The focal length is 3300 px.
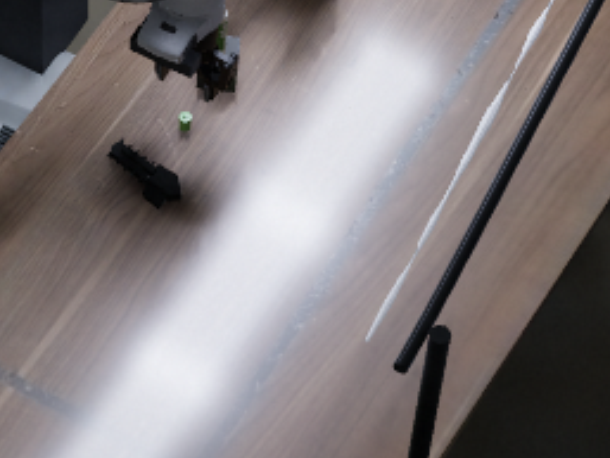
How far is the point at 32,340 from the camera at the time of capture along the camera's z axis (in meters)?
4.259

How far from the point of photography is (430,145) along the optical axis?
14.623ft

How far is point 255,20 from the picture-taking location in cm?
455.3

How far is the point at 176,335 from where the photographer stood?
4.275 meters

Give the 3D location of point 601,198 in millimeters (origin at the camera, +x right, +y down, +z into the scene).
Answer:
(398, -41, 4428)

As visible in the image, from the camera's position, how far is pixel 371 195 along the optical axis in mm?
4409

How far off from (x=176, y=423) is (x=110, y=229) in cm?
30.5

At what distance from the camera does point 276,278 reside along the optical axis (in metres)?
4.330

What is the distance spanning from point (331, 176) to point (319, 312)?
21.2cm

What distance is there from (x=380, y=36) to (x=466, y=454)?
35.32 inches

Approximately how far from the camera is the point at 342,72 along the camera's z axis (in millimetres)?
4514

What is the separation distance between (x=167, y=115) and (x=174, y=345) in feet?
1.182

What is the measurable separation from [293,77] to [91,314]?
0.467m

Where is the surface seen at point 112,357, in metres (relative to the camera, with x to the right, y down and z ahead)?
(-0.247, 0.165, 4.253)

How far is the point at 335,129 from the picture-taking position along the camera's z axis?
4.463m

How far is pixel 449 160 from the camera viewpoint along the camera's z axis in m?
4.447

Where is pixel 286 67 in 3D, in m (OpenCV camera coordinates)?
(-0.026, -0.221, 4.513)
